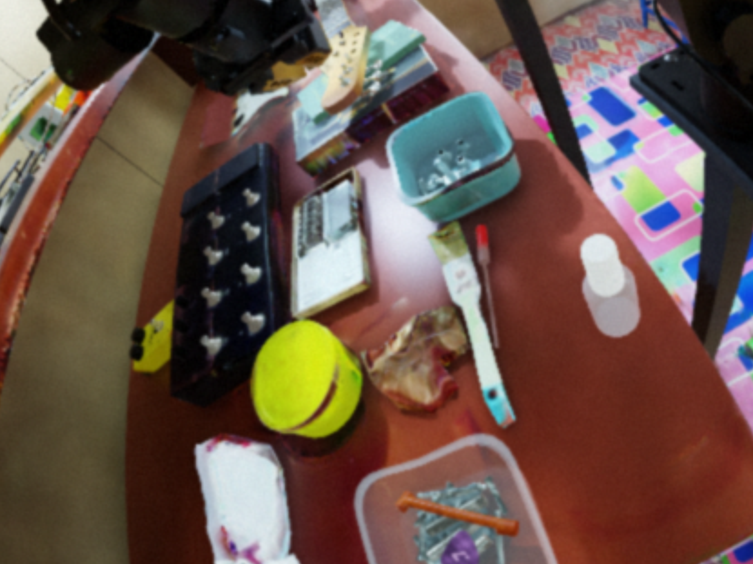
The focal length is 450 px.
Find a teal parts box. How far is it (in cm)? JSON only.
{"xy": [481, 189], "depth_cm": 34.9}
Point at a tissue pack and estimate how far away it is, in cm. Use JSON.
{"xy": [233, 488], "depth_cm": 31.4}
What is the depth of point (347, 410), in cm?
33.2
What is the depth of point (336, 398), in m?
0.319
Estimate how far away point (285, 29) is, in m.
0.256
